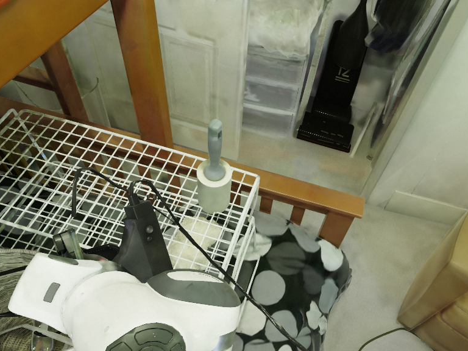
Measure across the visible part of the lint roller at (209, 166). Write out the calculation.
Actual span ≈ 5.6 cm
Opposite edges: (198, 166), (230, 166)
Apparent span = 230 − 198 = 32 px
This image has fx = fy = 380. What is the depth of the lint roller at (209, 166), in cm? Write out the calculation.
Distance from the camera = focal length × actual span ÷ apparent span = 380 × 5.6 ÷ 32 = 66.5 cm
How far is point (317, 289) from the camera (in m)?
1.14
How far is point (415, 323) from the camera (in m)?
1.68
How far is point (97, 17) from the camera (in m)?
1.78
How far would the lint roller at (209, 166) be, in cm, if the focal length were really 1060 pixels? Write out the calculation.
Distance from the camera = focal length × actual span ÷ apparent span = 1060 × 5.6 ÷ 32 = 185.5 cm
